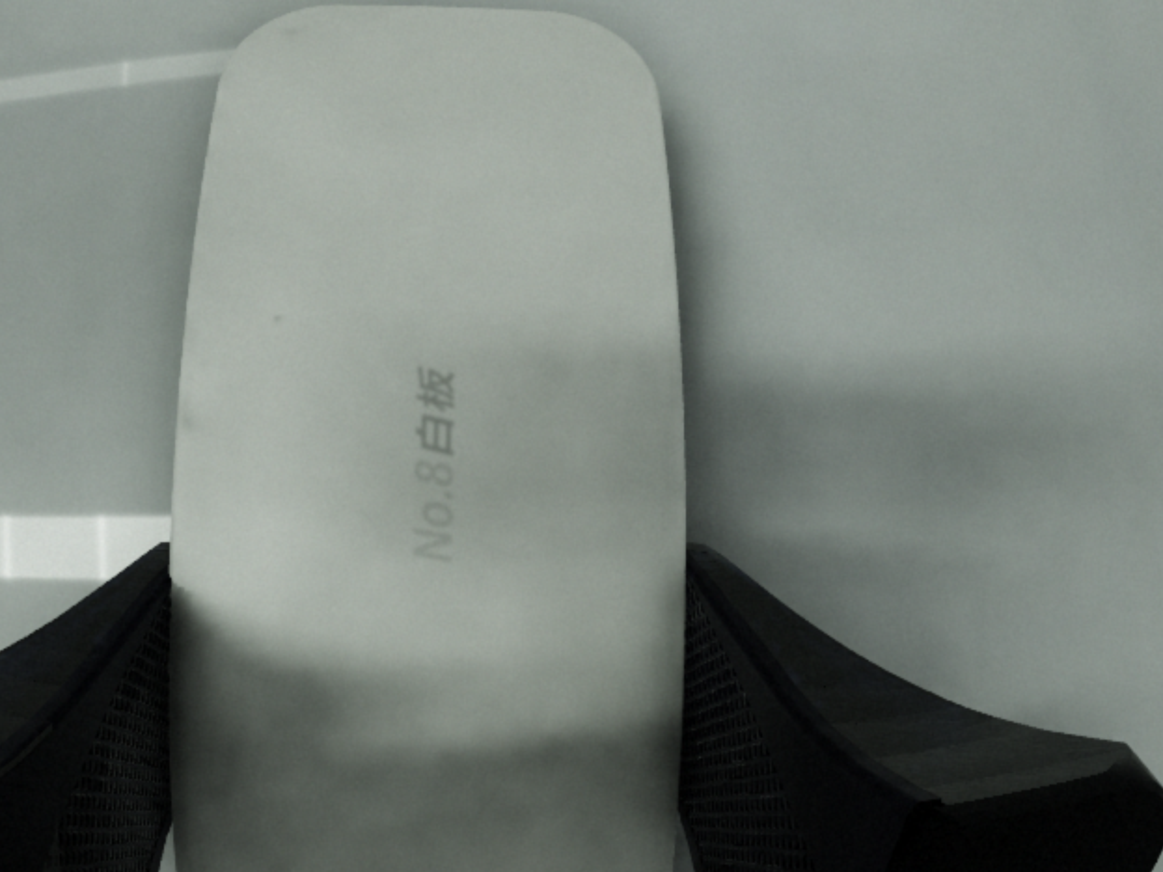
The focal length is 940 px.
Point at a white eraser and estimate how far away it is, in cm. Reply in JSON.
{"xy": [396, 194], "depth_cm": 11.3}
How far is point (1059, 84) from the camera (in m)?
0.15
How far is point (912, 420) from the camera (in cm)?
14.0
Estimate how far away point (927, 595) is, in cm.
13.4
